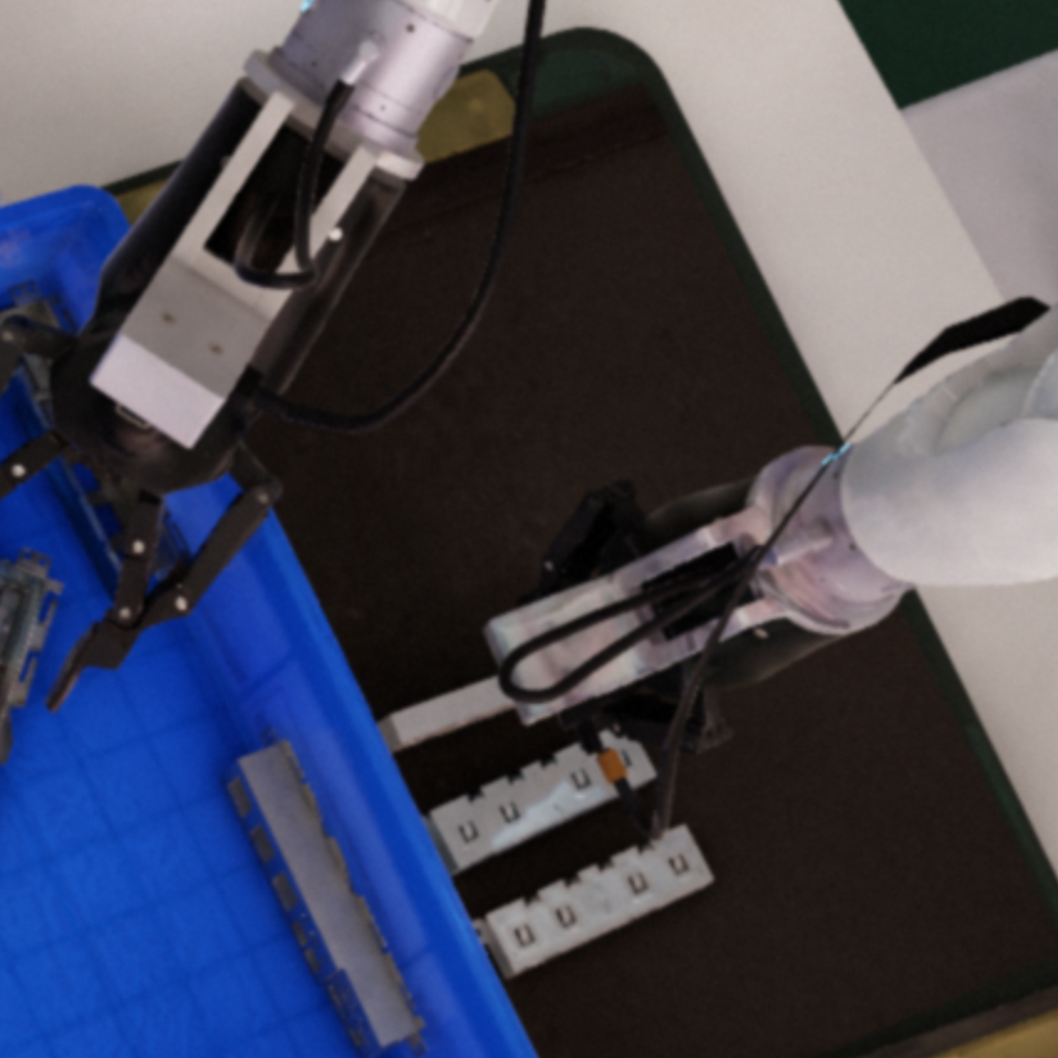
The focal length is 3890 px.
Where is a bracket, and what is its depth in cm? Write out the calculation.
Position in the image: (313, 880)
Endpoints: (250, 755), (391, 1048)
Apparent size = sqrt((391 - 250)^2 + (1048 - 755)^2) = 325 px
Real size: about 12.6 cm
Depth = focal length * real size / apparent size = 3890 * 12.6 / 325 = 150.8 cm
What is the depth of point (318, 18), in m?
1.401
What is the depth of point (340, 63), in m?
1.393
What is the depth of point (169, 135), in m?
1.980
